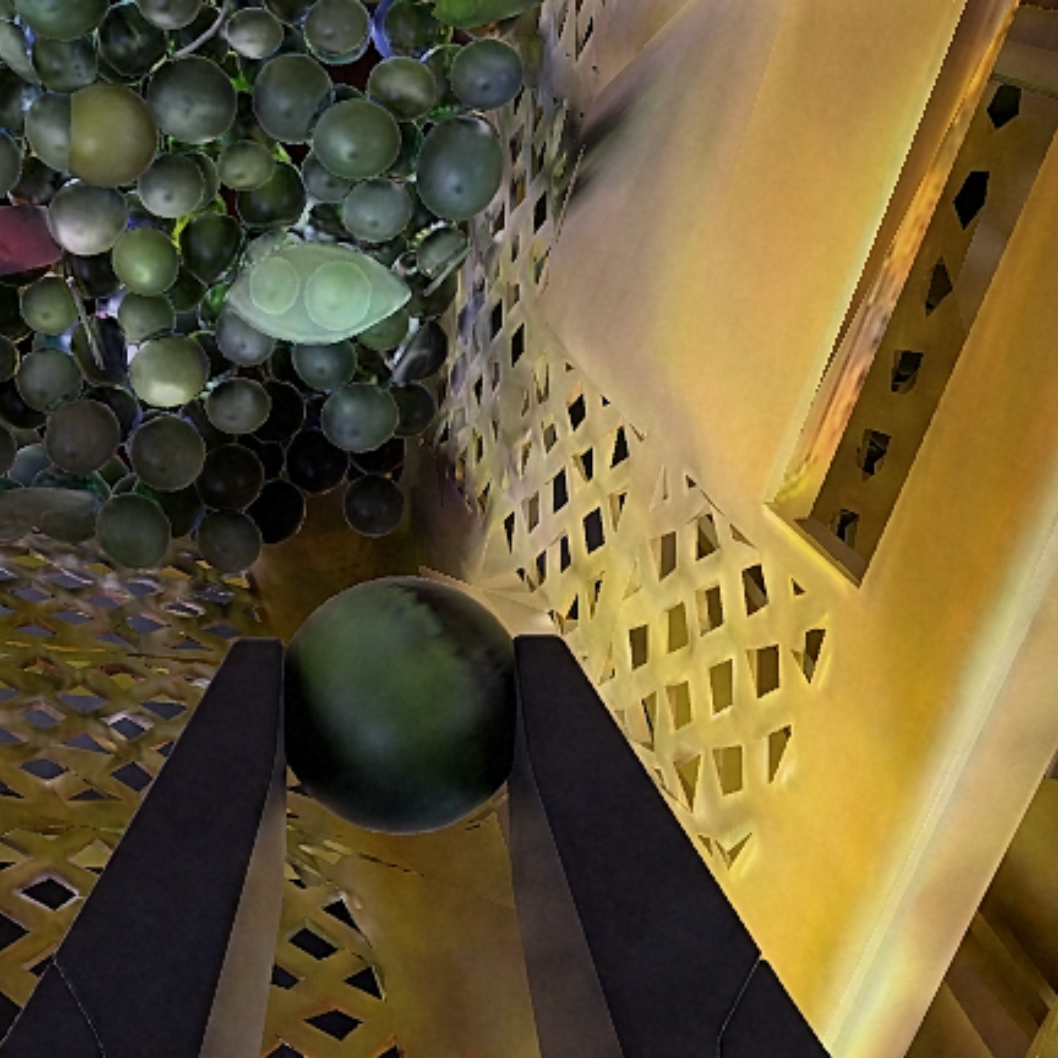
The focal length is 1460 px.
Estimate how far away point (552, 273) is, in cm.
36.1
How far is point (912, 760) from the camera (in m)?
0.23
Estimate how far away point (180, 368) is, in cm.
39.9
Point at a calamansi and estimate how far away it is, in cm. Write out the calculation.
Pixel: (94, 209)
Endpoints: (49, 211), (127, 226)
Apparent span = sqrt((127 - 49)^2 + (226 - 211)^2) = 79 px
Physical span: about 2.1 cm
Depth = focal length * physical span / apparent span = 1460 * 2.1 / 79 = 38.8 cm
